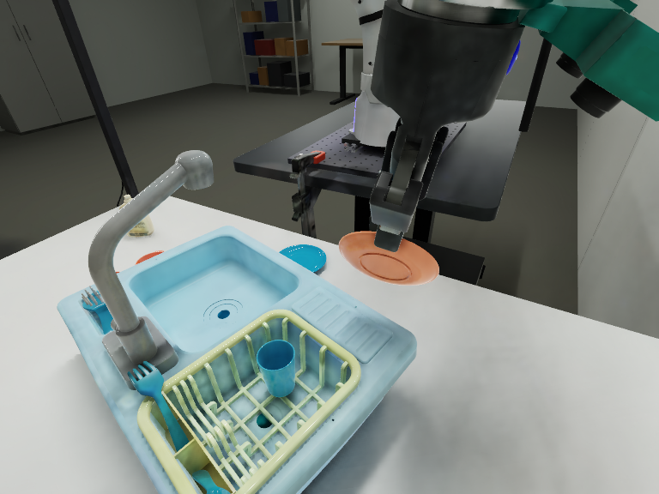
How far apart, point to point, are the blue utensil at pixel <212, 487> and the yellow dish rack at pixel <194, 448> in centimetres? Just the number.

4.4

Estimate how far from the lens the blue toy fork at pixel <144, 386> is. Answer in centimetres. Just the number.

32.1

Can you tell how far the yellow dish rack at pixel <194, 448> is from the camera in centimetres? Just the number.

29.5

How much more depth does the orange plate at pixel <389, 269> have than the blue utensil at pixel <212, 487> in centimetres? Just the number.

7.5

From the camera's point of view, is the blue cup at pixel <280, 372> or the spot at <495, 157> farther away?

spot at <495, 157>

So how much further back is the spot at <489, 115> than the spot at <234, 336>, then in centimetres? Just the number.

70.5

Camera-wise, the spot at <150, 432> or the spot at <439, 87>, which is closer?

spot at <439, 87>

